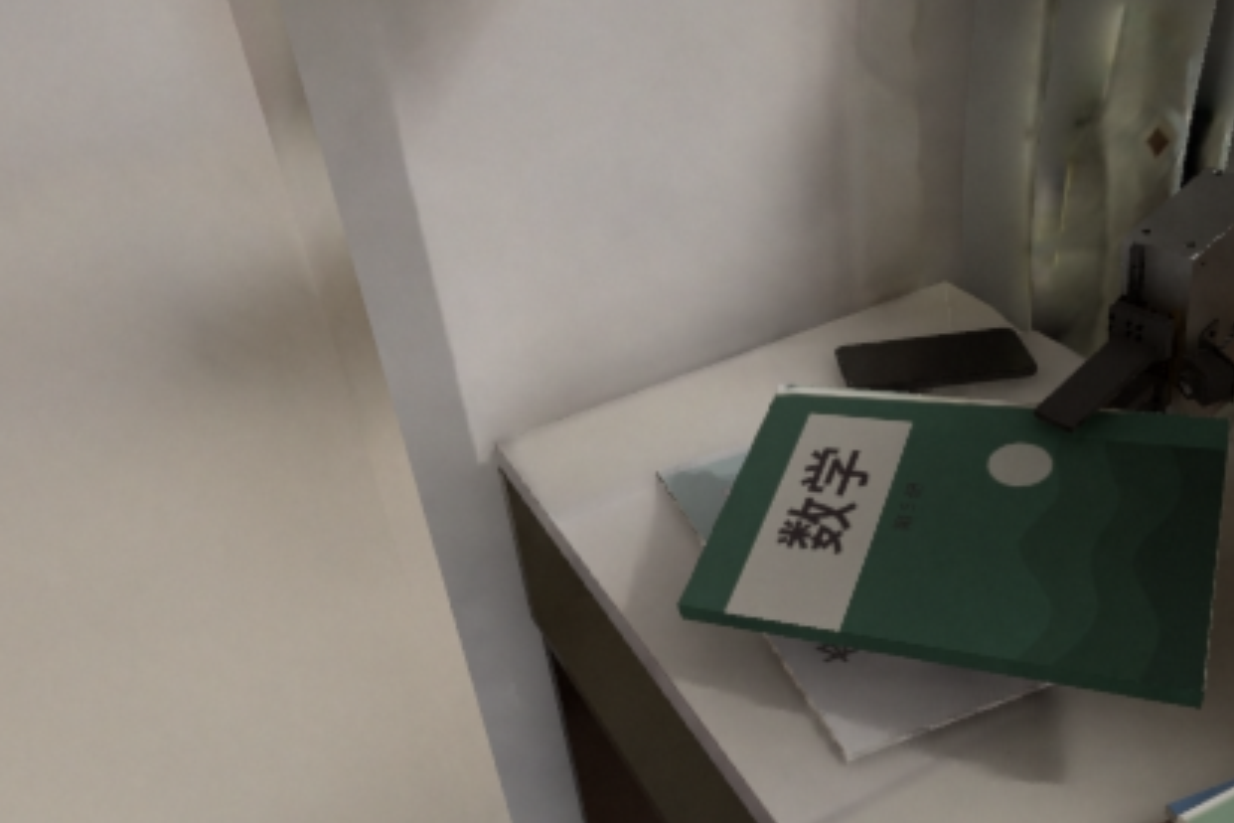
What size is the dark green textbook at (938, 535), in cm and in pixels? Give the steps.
Physical size ≈ 26.1 cm
Endpoints: (718, 514), (1216, 563)
Size in pixels = √((1216 − 718)² + (563 − 514)²) = 500 px
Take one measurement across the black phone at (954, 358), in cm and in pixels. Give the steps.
Physical size ≈ 14.6 cm
Endpoints: (841, 371), (1027, 350)
Size in pixels = √((1027 − 841)² + (371 − 350)²) = 187 px
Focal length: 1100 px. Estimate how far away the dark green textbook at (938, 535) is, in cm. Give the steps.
Distance from the camera = focal length × physical size / size in pixels = 1100 × 26.1 / 500 = 57.4 cm
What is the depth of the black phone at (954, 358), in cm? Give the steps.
Distance from the camera = focal length × physical size / size in pixels = 1100 × 14.6 / 187 = 85.9 cm
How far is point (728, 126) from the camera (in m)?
0.799
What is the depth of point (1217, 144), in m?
0.793
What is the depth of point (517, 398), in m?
0.832
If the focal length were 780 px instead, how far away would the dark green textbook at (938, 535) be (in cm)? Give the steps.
Distance from the camera = focal length × physical size / size in pixels = 780 × 26.1 / 500 = 40.7 cm
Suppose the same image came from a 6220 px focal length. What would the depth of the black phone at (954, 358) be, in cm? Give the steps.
Distance from the camera = focal length × physical size / size in pixels = 6220 × 14.6 / 187 = 485.6 cm
